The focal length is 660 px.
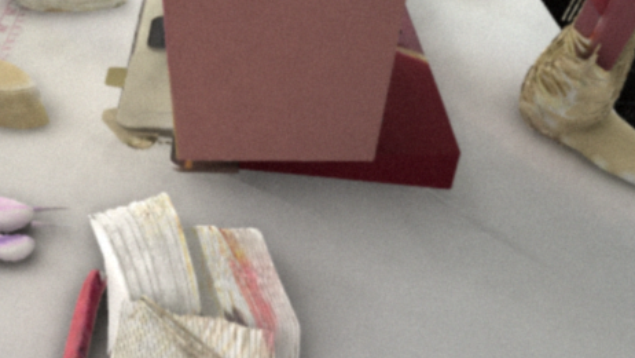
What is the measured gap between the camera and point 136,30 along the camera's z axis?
0.530 meters

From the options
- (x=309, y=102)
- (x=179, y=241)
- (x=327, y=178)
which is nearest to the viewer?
(x=179, y=241)

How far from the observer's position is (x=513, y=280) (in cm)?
40.7

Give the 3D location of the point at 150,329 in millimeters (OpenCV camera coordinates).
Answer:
(-75, 68, 290)

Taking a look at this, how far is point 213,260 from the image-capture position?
339 millimetres

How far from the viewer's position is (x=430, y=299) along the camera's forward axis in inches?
15.00

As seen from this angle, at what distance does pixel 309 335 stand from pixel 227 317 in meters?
0.052

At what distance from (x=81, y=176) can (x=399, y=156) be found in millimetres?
203

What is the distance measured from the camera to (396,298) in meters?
0.376

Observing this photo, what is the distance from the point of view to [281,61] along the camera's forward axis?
0.364 m

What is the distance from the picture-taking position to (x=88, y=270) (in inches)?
13.66

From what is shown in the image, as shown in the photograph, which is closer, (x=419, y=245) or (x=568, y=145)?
(x=419, y=245)

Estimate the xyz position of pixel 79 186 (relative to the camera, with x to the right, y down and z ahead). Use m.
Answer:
(-0.144, 0.005, 0.392)

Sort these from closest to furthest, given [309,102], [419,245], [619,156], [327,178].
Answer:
1. [309,102]
2. [419,245]
3. [327,178]
4. [619,156]

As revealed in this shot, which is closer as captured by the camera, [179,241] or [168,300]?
[168,300]

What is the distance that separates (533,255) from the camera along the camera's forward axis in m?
0.427

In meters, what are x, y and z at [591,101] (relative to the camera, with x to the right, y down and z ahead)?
(0.205, -0.058, 0.502)

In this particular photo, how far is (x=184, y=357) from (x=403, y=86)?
28.6cm

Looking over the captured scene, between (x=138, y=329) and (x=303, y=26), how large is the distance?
6.91 inches

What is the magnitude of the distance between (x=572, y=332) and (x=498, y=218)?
94mm

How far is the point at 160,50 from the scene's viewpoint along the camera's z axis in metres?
0.509

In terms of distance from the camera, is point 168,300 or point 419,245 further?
point 419,245

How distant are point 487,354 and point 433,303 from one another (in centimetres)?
4.1
